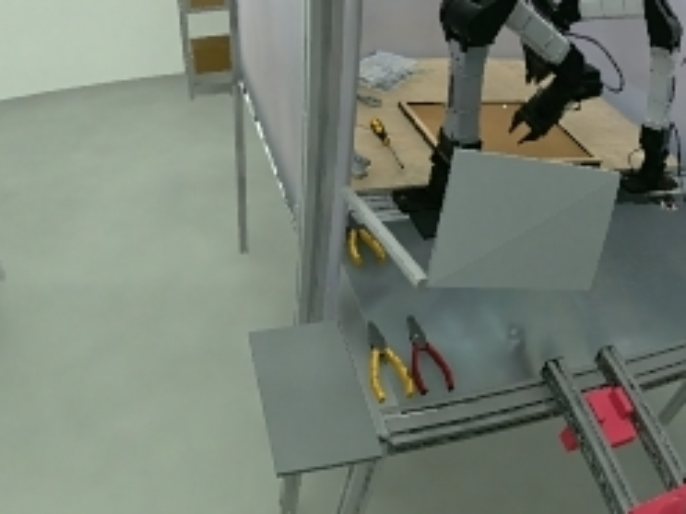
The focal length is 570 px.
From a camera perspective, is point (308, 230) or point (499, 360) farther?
point (499, 360)

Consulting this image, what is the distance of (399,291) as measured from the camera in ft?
3.11

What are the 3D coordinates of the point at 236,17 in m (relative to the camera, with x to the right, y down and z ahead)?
(-0.290, -0.715, 1.579)

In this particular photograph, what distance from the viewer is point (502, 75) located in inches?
68.79

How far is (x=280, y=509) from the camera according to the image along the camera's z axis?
1.35 meters

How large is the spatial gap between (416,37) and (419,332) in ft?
4.04

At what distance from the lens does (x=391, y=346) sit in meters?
0.85

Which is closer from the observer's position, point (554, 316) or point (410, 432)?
point (410, 432)

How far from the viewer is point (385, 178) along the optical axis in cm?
120.8

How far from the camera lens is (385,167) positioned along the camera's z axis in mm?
1242

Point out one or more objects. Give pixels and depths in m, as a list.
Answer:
- clear plastic organizer box (383, 64): 1.609 m

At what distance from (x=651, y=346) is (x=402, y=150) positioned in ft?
2.27

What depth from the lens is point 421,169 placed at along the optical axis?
124.7cm

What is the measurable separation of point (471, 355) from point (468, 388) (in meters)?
0.06

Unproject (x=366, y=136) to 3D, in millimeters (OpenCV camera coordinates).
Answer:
(61, -284, 1343)

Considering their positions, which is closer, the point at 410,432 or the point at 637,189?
the point at 410,432

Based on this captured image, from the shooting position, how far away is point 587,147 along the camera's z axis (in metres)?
1.38

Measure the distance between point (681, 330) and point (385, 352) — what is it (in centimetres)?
58.4
